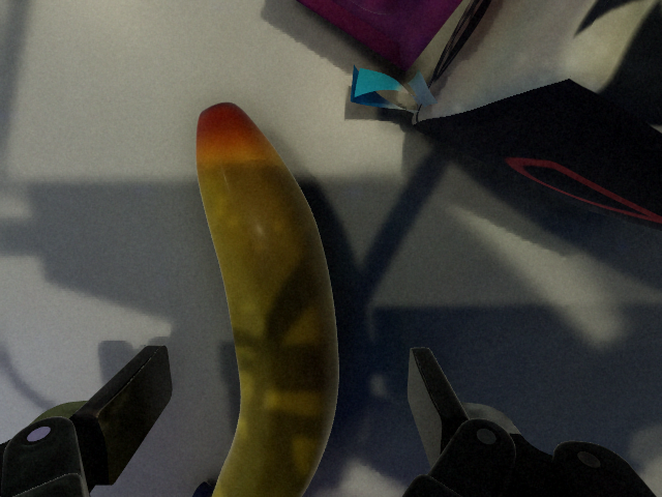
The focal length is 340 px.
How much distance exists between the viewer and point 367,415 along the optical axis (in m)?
0.156

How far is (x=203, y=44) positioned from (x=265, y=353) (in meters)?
0.108

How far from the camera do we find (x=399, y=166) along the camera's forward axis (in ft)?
0.421

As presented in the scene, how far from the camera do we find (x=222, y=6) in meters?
0.115

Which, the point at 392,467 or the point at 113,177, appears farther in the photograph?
the point at 392,467

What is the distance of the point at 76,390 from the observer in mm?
153

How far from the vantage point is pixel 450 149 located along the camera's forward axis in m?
0.127

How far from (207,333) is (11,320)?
8.4 cm

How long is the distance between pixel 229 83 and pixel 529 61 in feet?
0.327

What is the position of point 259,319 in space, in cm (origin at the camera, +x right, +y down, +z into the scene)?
(-2.2, 2.2, 10.4)

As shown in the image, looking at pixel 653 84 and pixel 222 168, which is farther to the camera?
pixel 222 168

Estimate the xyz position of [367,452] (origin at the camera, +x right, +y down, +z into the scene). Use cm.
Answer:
(1.8, 9.8, 16.2)

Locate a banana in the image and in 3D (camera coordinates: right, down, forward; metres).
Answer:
(298,299), at (-0.010, 0.016, 0.104)

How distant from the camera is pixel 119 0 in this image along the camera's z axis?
115 mm

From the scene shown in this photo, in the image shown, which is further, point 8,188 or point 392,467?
point 392,467

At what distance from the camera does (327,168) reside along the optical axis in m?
0.129

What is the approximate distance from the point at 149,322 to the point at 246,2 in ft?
0.424

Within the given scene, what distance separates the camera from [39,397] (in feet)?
0.505
